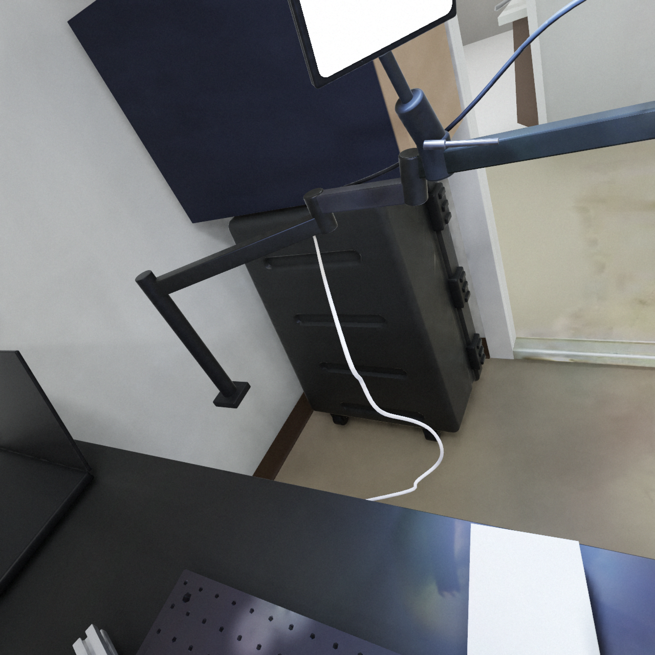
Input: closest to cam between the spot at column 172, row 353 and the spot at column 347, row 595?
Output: the spot at column 347, row 595
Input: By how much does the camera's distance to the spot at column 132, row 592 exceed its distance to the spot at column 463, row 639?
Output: about 6.5 inches
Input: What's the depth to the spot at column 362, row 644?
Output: about 15.9 inches
